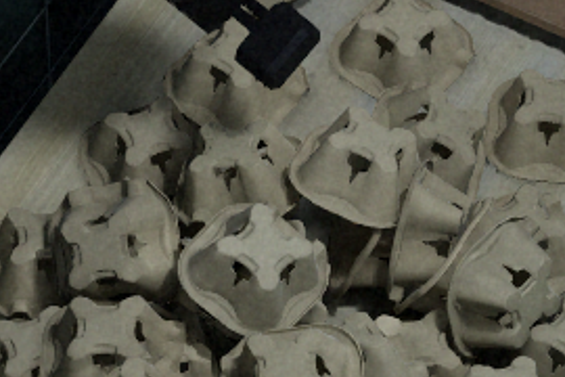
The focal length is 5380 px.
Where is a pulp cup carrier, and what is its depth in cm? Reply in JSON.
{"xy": [218, 277], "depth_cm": 428.0}
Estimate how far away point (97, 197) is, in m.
4.364
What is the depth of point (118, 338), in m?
4.268
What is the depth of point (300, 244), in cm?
428.7
